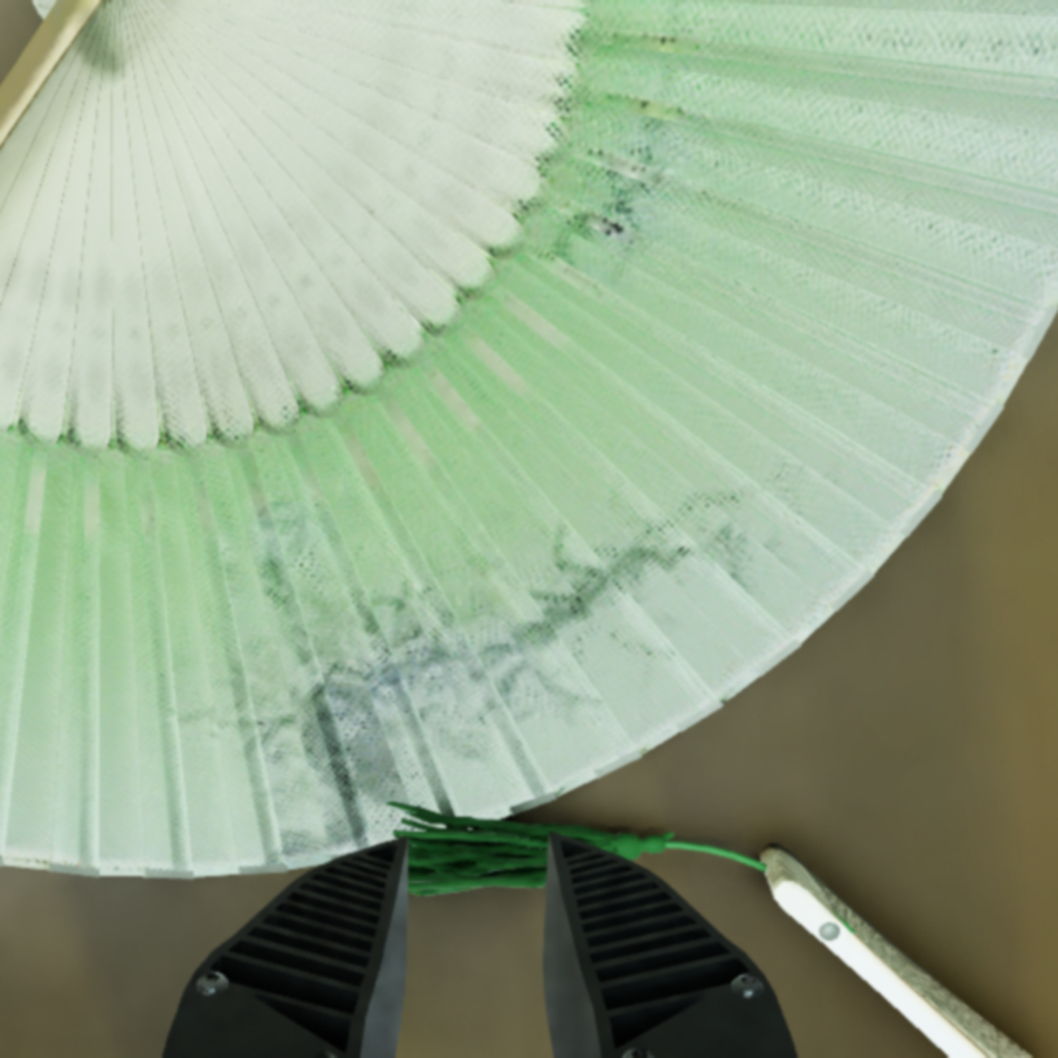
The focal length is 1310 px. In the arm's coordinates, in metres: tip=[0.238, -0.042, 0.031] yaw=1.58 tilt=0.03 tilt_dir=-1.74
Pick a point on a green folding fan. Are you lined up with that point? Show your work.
Green folding fan: pixel (508, 852)
Going straight down, the gripper lands at: (487, 704)
Gap right in the picture ≈ 0.005 m
Gap up in the picture ≈ -0.030 m
Picture right, in the arm's axes = (cos(yaw), sin(yaw)) = (cos(1.58), sin(1.58)) = (-0.009, 1.000)
Picture up, in the arm's axes = (-sin(yaw), cos(yaw)) = (-1.000, -0.009)
Move = gap right * picture right + gap up * picture up = 0.005 * (-0.009, 1.000) + (-0.030) * (-1.000, -0.009) = (0.030, 0.005) m
New position = tip + move = (0.238, -0.042) + (0.030, 0.005) = (0.268, -0.037) m
Length of the move = sqrt(0.030^2 + 0.005^2) = 0.030 m
Lined up (within 0.02 m)? 0.030 >= 0.02, so no
